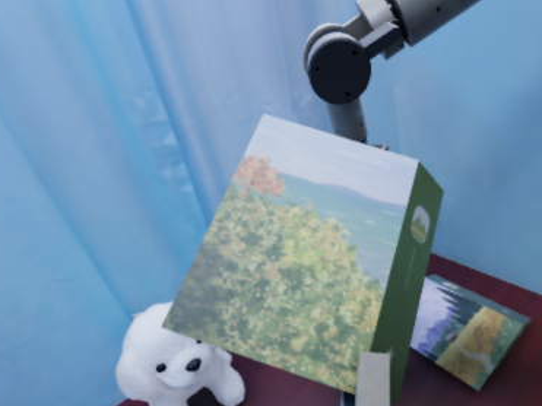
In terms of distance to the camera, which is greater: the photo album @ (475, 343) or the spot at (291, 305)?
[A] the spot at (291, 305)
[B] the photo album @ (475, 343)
[B] the photo album @ (475, 343)
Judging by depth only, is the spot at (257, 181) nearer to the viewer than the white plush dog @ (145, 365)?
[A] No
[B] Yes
[B] Yes
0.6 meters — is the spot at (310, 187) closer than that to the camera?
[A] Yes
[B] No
[A] Yes
